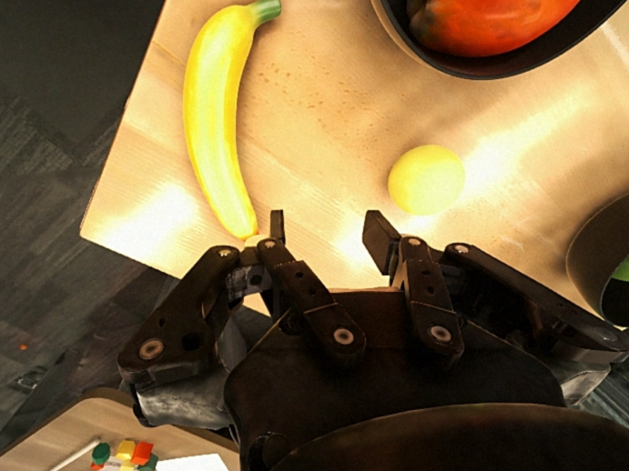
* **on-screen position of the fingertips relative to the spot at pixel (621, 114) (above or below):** below
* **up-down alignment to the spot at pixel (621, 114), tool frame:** 5.1 centimetres up
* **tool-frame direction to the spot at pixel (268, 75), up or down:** up
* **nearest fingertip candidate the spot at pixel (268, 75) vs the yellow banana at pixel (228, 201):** the yellow banana
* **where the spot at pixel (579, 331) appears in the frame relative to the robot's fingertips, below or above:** below
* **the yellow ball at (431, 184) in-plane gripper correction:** 9.0 centimetres right; 0.9 centimetres up
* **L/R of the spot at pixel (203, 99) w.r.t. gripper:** left
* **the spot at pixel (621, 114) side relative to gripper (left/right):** right
